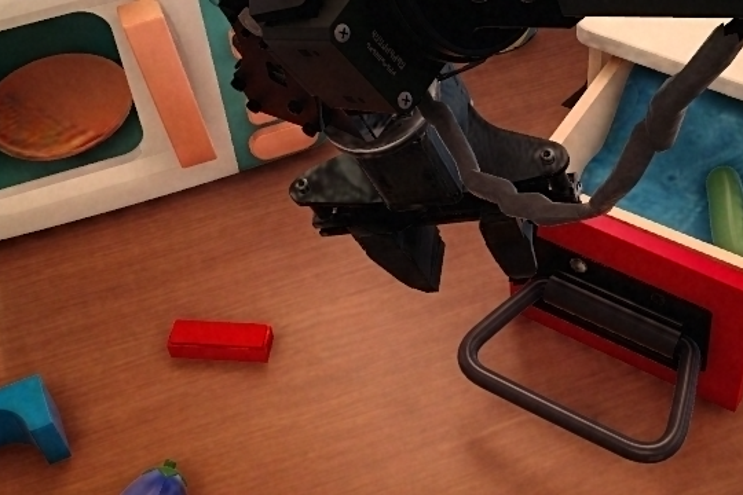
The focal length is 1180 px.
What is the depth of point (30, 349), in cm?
57.3
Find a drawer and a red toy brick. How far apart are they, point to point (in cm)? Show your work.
Drawer: pixel (718, 305), depth: about 48.1 cm
Red toy brick: pixel (251, 340), depth: about 55.4 cm
Gap in the image plane: about 20.3 cm
Depth gap = 55.4 - 48.1 = 7.3 cm
Distance = sqrt(gap in the image plane^2 + depth gap^2) = sqrt(20.3^2 + 7.3^2) = 21.6 cm
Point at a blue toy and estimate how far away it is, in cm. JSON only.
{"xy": [29, 398], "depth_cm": 51.9}
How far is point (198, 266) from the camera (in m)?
0.60
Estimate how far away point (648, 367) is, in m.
0.54
